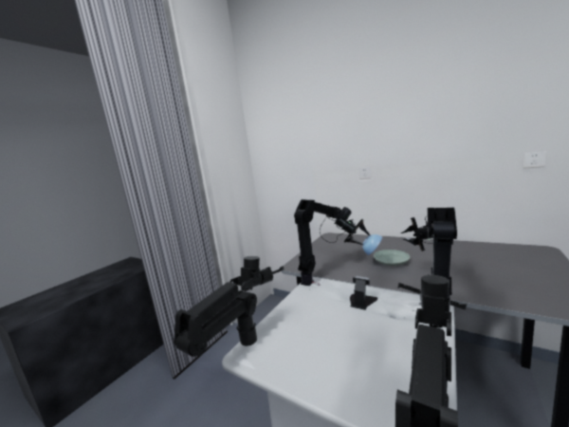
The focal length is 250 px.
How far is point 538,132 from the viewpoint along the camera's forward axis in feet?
4.63

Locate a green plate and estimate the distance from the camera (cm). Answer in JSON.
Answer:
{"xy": [392, 257], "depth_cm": 158.1}

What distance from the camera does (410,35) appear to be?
5.179ft

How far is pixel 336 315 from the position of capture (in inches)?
42.92

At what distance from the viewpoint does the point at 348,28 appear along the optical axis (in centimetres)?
173.8

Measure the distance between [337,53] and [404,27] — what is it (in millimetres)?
430

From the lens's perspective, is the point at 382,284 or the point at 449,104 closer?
the point at 382,284

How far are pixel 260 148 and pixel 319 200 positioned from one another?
2.441 feet

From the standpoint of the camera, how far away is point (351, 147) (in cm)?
193.2

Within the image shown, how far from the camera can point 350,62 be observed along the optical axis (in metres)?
1.78

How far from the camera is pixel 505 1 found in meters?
1.34

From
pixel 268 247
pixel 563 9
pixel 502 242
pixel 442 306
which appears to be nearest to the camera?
pixel 442 306

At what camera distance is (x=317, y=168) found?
83.38 inches

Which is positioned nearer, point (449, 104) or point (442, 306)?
point (442, 306)

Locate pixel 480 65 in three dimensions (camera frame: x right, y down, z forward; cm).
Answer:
(108.7, -82.4, 145.7)

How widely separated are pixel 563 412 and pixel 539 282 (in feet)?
1.67

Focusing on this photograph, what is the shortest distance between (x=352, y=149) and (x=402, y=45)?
69.1 cm

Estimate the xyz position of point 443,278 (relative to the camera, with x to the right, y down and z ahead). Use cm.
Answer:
(40.0, 16.3, 66.2)
